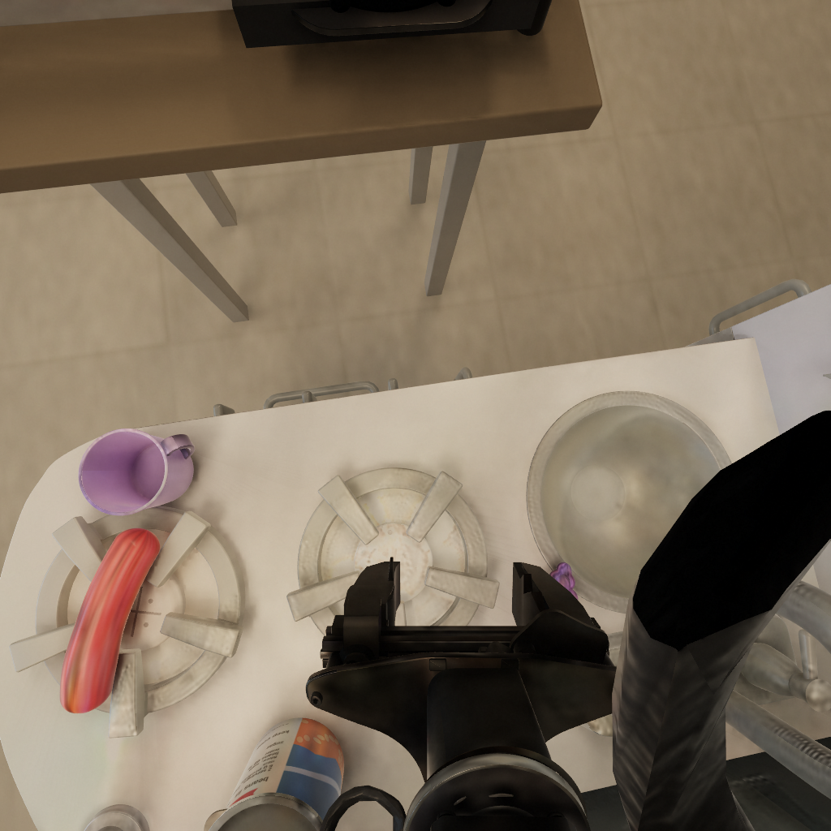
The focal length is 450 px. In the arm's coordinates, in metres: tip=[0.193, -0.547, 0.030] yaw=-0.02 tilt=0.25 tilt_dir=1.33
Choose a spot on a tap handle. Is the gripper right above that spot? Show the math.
Tap handle: at (772, 671)
Where the gripper would land: (431, 544)
Error right in the picture: about 0.212 m
Error up in the picture: about -0.074 m
Picture right, in the arm's axes = (cos(yaw), sin(yaw)) = (cos(-0.02), sin(-0.02)) = (1.000, -0.020)
Picture up, in the arm's axes = (-sin(yaw), cos(yaw)) = (0.020, 1.000)
Move = error right * picture right + error up * picture up = 0.212 * (1.000, -0.020) + (-0.074) * (0.020, 1.000) = (0.211, -0.078) m
New position = tip + move = (0.193, -0.547) + (0.211, -0.078) = (0.404, -0.625) m
Length of the move = sqrt(0.211^2 + (-0.078)^2) = 0.225 m
Lined up (within 0.02 m)? 0.225 >= 0.02, so no
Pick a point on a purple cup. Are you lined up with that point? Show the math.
Purple cup: at (122, 475)
Where the gripper would land: (431, 544)
Error right in the picture: about -0.210 m
Error up in the picture: about 0.048 m
Picture right, in the arm's axes = (cos(yaw), sin(yaw)) = (cos(-0.02), sin(-0.02)) = (1.000, -0.020)
Picture up, in the arm's axes = (-sin(yaw), cos(yaw)) = (0.020, 1.000)
Move = error right * picture right + error up * picture up = -0.210 * (1.000, -0.020) + 0.048 * (0.020, 1.000) = (-0.209, 0.052) m
New position = tip + move = (0.193, -0.547) + (-0.209, 0.052) = (-0.016, -0.495) m
Length of the move = sqrt((-0.209)^2 + 0.052^2) = 0.215 m
Lined up (within 0.02 m)? 0.215 >= 0.02, so no
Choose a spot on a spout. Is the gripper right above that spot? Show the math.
Spout: at (785, 747)
Where the gripper would land: (431, 544)
Error right in the picture: about 0.165 m
Error up in the picture: about -0.083 m
Picture right, in the arm's axes = (cos(yaw), sin(yaw)) = (cos(-0.02), sin(-0.02)) = (1.000, -0.020)
Picture up, in the arm's axes = (-sin(yaw), cos(yaw)) = (0.020, 1.000)
Move = error right * picture right + error up * picture up = 0.165 * (1.000, -0.020) + (-0.083) * (0.020, 1.000) = (0.163, -0.086) m
New position = tip + move = (0.193, -0.547) + (0.163, -0.086) = (0.356, -0.633) m
Length of the move = sqrt(0.163^2 + (-0.086)^2) = 0.184 m
Lined up (within 0.02 m)? 0.184 >= 0.02, so no
